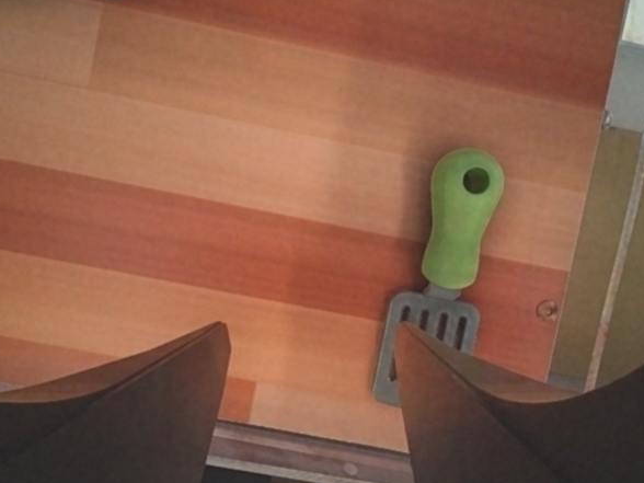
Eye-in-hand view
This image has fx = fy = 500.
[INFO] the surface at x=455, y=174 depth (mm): 158
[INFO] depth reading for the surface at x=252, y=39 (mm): 171
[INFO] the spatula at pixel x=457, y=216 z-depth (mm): 159
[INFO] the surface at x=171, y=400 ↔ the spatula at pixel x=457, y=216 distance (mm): 104
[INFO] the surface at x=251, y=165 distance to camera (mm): 174
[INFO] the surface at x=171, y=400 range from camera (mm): 93
